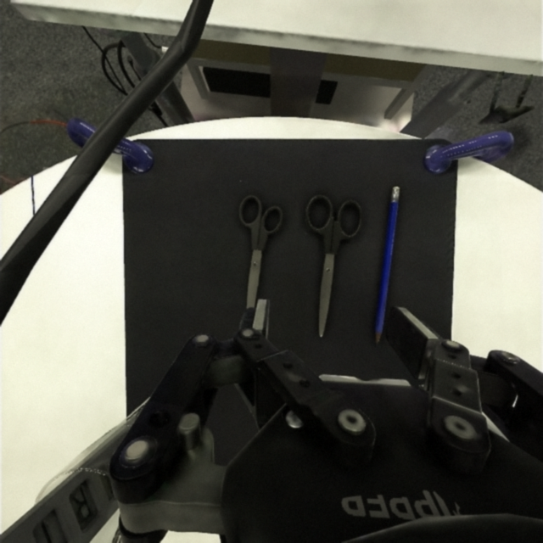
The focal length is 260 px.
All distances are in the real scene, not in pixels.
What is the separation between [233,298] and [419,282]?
210mm

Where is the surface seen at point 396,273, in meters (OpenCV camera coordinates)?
(0.140, 0.002, 0.291)

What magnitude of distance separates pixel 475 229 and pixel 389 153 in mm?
128

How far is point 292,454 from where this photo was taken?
0.207 ft

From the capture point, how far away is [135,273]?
29.5 cm

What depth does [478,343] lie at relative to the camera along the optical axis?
0.295 meters

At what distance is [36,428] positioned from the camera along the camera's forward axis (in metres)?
0.307

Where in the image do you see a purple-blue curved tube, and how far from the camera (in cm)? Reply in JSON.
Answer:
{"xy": [478, 145], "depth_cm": 25.8}

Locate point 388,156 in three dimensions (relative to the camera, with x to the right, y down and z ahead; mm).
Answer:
(129, -127, 286)

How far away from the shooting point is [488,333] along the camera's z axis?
295 mm

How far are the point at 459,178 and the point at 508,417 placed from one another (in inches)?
10.76

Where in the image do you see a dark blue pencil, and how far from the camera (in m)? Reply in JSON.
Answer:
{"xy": [391, 235], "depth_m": 0.282}

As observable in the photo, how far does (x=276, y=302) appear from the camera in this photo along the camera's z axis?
0.295 m

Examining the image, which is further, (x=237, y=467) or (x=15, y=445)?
(x=15, y=445)

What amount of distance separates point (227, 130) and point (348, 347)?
279 millimetres

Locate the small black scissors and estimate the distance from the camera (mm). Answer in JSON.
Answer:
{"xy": [261, 244], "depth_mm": 285}

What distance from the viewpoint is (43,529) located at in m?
0.181

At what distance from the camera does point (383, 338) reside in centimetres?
29.4

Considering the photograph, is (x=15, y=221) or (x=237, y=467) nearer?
(x=237, y=467)

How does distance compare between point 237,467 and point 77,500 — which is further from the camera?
point 77,500
